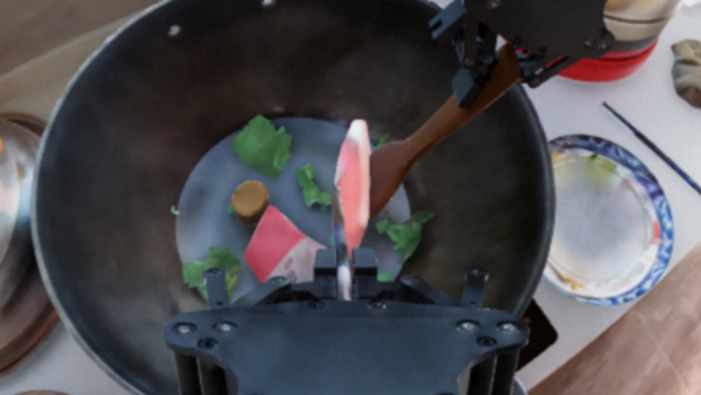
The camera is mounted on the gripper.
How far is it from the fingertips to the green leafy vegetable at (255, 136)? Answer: 284 mm
